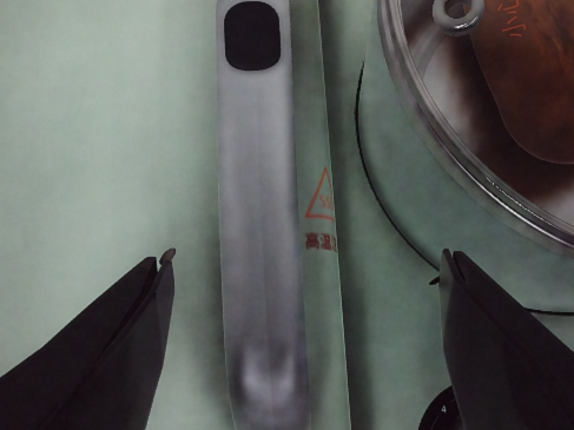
(1) Can you tell how far the surface at (x=472, y=212) is from the camera (centimeters)? Format: JSON
Solution: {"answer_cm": 18.7}
(2) Quick one: how much further out is the green pot at pixel (x=521, y=256) than the surface at (x=142, y=368) (centimeters)? Format: JSON
Solution: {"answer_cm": 7.6}
(3) What's the spatial distance between the green pot at pixel (x=521, y=256) and the surface at (x=209, y=239) (centimeters)? Format: JSON
Solution: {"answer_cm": 9.6}
